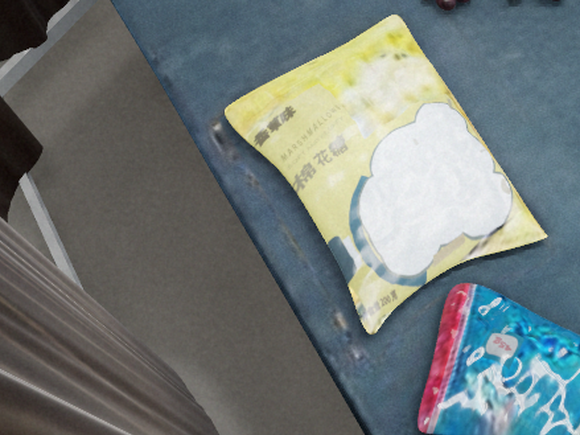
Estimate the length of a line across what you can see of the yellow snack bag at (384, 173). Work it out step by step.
Physical size ≈ 22.3 cm
Edges: (310, 60), (447, 269)
Size in pixels = √((447 − 310)² + (269 − 60)²) = 250 px
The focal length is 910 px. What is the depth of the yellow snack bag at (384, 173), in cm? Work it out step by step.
Depth = focal length × physical size ÷ size in pixels = 910 × 22.3 ÷ 250 = 81.2 cm
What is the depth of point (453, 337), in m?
0.720
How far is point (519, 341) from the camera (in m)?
0.708
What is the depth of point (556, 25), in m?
0.836
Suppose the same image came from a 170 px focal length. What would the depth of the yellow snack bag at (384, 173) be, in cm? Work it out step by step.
Depth = focal length × physical size ÷ size in pixels = 170 × 22.3 ÷ 250 = 15.2 cm
